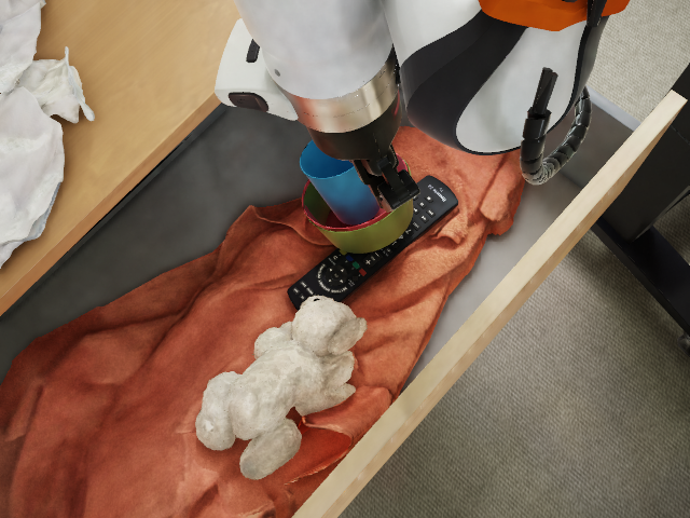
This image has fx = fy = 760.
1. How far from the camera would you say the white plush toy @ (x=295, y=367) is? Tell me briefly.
71.4 centimeters.
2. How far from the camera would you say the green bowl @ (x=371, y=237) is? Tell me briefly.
77.7 centimeters.
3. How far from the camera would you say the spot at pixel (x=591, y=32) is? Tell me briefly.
35.9 centimeters.
